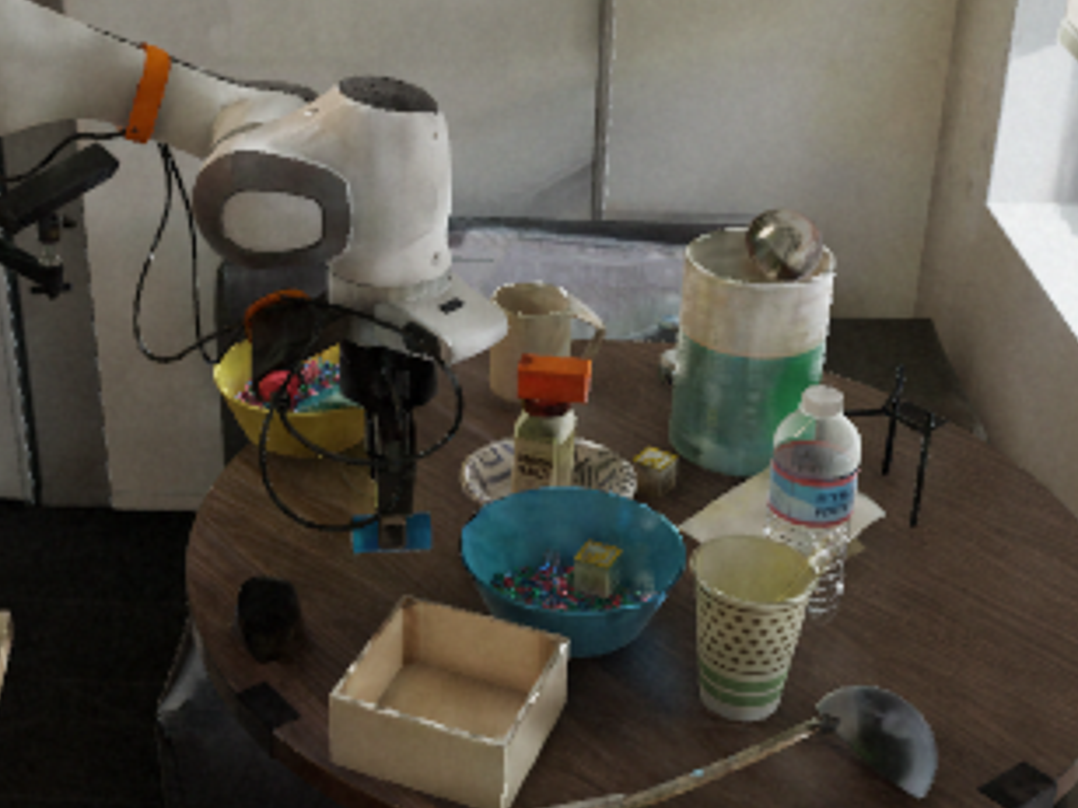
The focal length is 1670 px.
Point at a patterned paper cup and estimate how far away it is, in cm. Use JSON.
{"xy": [729, 669], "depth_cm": 119.7}
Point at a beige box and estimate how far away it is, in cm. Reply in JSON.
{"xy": [460, 690], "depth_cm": 125.1}
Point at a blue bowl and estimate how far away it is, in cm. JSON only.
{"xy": [512, 526], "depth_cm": 137.6}
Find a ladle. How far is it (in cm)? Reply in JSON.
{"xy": [911, 739], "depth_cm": 110.5}
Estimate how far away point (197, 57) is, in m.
2.964
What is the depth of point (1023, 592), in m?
1.345
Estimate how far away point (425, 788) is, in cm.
115.9
